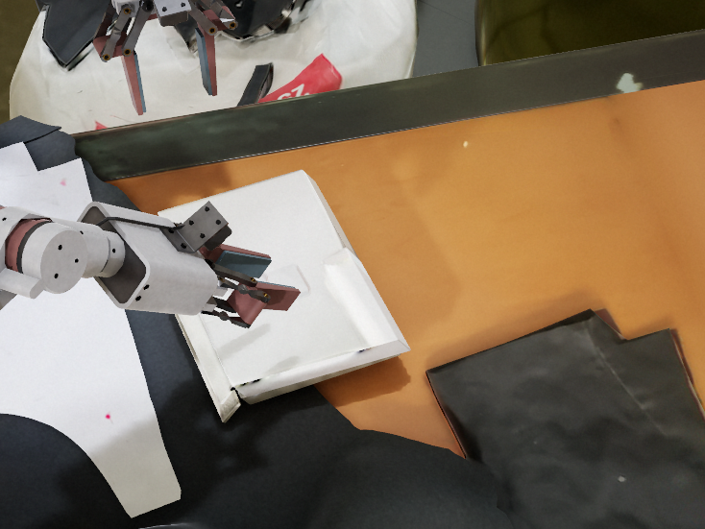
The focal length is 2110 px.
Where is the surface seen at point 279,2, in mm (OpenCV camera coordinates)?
(-73, -264, 2125)

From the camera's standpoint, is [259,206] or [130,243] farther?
[259,206]

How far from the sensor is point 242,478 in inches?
68.65

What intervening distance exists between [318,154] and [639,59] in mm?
337

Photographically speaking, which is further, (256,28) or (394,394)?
(256,28)

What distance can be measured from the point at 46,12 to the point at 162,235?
70.0cm

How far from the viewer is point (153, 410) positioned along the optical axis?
1.79 metres

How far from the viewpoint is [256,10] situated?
7.000 ft

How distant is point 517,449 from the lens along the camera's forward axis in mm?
1766

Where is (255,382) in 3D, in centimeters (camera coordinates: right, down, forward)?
(-8.1, 9.8, 175.3)

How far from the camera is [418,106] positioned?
79.61 inches

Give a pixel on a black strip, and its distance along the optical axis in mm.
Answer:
(256, 85), 2115 mm

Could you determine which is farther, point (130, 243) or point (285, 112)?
point (285, 112)

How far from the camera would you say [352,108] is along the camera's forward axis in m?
2.02

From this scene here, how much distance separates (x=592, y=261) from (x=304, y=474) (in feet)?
1.14

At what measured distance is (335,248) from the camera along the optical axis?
183.6cm

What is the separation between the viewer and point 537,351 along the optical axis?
6.004ft

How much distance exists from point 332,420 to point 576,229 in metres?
0.31
